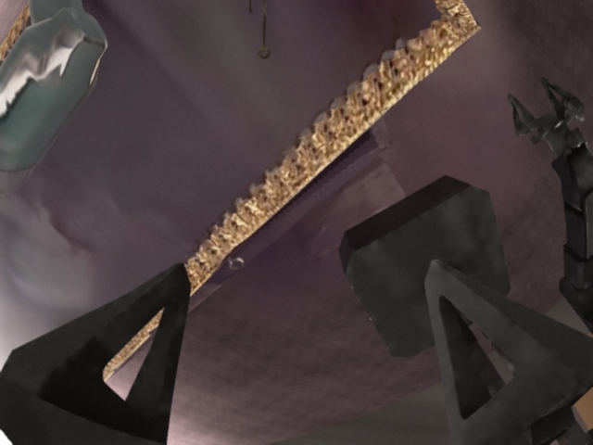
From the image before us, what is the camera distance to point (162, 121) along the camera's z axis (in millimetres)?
179

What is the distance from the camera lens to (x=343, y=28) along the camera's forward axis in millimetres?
156

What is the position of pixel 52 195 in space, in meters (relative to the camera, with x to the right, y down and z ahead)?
(-0.225, -0.025, 0.198)

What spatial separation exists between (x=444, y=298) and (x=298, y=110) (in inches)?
5.46

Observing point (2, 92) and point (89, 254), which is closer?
point (2, 92)

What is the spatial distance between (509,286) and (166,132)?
1.33m

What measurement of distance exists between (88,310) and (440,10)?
1.341ft

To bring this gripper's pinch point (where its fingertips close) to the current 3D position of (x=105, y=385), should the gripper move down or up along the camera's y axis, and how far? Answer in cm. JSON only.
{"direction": "down", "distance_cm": 2.1}

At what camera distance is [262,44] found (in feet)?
0.53

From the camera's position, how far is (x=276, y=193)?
192mm

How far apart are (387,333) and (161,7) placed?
1.18 m

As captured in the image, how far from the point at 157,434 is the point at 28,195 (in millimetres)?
273

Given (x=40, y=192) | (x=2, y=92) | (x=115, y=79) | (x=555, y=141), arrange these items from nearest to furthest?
1. (x=2, y=92)
2. (x=115, y=79)
3. (x=40, y=192)
4. (x=555, y=141)

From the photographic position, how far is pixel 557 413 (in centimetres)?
4.1

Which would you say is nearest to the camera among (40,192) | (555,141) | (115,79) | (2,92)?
(2,92)

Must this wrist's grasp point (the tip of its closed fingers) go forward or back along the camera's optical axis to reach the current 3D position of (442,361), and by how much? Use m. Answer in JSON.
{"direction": "back", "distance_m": 0.020}

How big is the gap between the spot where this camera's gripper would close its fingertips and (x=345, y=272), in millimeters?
893

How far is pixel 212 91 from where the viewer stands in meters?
0.17

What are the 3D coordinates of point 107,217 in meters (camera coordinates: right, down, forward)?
(-0.157, -0.004, 0.203)

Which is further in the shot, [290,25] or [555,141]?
[555,141]

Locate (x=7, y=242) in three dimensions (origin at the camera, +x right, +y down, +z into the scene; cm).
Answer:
(-34.2, 2.4, 21.8)

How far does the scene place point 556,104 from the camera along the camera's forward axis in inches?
14.72

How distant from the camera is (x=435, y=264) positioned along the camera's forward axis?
10.2 centimetres

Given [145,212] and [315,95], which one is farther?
[145,212]

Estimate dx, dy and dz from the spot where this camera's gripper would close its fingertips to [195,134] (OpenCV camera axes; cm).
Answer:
(-7.3, -8.0, 7.0)

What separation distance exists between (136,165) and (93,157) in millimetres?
45

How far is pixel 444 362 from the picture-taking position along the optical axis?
89 millimetres
